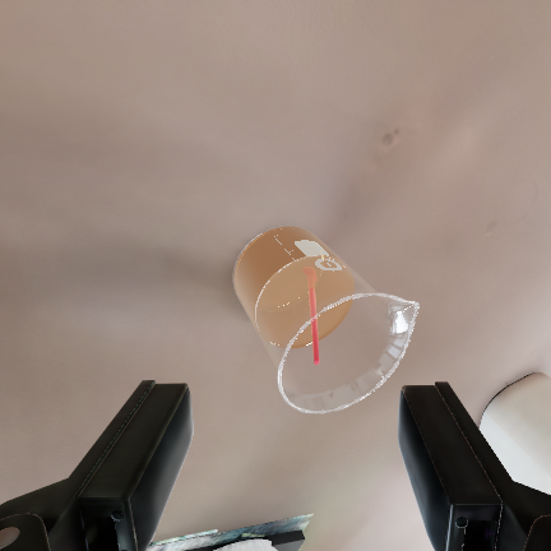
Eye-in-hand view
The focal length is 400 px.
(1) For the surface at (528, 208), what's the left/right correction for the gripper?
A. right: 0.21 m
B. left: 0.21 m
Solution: A. right: 0.21 m
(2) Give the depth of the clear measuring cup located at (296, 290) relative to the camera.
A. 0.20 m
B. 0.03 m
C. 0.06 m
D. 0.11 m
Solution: A. 0.20 m
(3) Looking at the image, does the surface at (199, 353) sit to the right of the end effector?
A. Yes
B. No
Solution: B. No
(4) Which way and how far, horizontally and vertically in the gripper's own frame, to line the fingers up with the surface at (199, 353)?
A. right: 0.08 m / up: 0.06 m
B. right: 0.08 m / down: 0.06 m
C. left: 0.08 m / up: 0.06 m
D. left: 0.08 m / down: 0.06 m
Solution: D. left: 0.08 m / down: 0.06 m
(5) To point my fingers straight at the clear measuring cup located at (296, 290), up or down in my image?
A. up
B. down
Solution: A. up
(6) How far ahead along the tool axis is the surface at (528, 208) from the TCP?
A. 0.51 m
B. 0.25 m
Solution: B. 0.25 m
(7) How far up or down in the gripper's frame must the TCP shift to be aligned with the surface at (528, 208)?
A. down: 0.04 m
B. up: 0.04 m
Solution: B. up: 0.04 m
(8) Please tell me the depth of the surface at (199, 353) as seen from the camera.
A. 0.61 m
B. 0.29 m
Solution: B. 0.29 m
